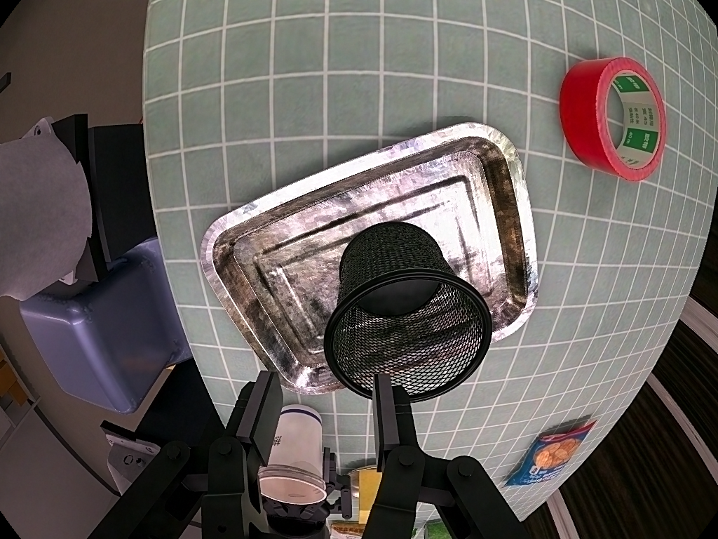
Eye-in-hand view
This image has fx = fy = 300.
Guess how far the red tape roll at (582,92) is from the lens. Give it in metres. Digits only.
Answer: 0.148
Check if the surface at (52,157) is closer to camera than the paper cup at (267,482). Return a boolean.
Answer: True
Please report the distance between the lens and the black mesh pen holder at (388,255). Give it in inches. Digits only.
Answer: 6.5
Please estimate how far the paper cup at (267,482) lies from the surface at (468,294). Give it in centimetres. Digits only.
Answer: 28.2
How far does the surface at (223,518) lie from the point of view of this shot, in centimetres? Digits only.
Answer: 5.3
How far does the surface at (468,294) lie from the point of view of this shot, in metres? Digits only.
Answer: 0.135
